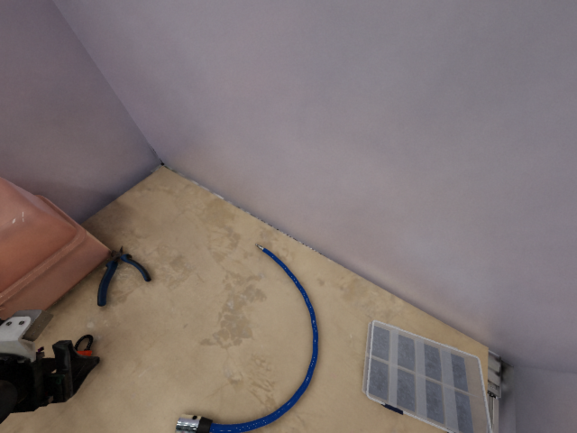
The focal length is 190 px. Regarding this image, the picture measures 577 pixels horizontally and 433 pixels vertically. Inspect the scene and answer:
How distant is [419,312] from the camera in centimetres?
48.0

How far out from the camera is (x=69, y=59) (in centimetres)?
44.8

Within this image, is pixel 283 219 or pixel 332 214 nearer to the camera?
pixel 332 214

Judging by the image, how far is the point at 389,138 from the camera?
0.231m

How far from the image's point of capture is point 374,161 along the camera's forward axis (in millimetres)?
263

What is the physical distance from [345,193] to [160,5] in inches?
15.23

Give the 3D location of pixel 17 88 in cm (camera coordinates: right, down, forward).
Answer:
(-58.2, -27.4, 41.1)

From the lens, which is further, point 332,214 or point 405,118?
point 332,214

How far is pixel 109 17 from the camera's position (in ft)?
1.115

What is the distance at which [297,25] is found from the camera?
20.0 cm

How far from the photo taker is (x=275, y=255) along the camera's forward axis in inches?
21.14

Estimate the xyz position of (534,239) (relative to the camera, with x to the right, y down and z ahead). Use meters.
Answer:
(0.289, 0.027, 0.225)

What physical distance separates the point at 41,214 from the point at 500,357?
1039 mm

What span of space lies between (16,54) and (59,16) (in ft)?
0.388

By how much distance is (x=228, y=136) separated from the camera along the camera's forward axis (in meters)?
0.402

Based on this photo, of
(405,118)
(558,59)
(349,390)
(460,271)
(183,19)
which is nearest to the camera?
(558,59)

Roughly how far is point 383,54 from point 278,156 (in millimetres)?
216
